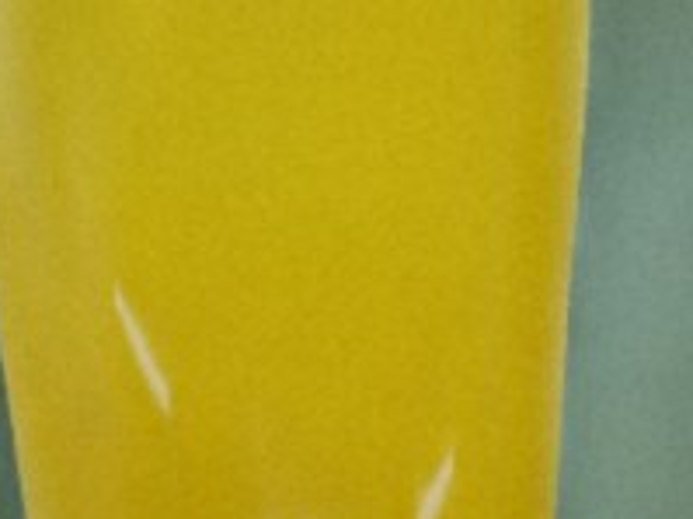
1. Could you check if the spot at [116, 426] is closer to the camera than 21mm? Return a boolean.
False
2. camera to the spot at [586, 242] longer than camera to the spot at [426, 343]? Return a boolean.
True
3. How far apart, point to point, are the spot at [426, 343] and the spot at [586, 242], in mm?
50
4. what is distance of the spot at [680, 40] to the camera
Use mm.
95
